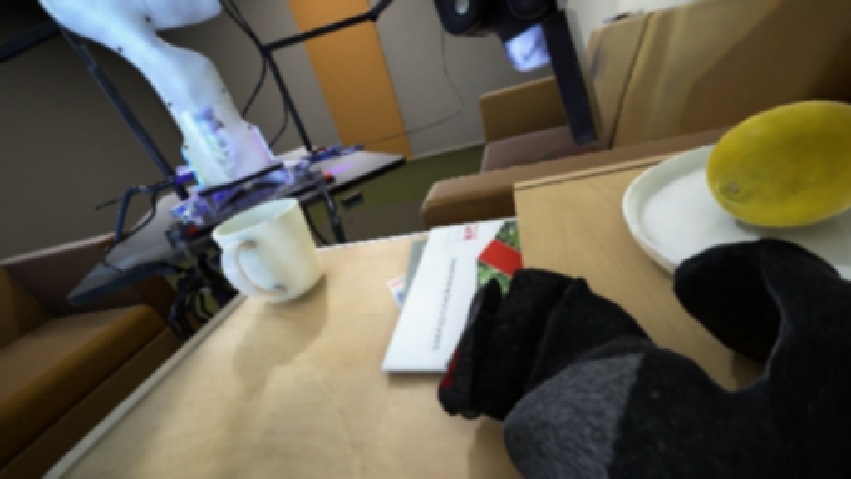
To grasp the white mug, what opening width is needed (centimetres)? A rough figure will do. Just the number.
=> 10
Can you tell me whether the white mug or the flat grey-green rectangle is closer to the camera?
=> white mug
